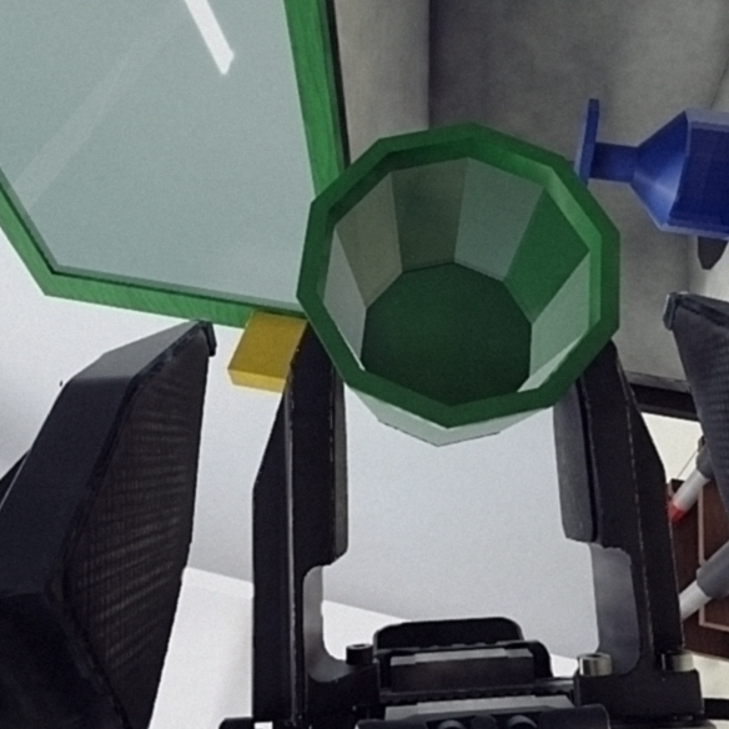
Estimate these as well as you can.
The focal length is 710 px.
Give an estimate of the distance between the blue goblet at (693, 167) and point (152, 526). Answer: 22.4 centimetres
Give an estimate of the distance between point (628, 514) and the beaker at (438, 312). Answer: 5.4 centimetres
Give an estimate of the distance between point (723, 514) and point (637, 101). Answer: 22.2 centimetres
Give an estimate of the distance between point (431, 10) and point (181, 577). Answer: 31.5 centimetres
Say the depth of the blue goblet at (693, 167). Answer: 23.5 centimetres
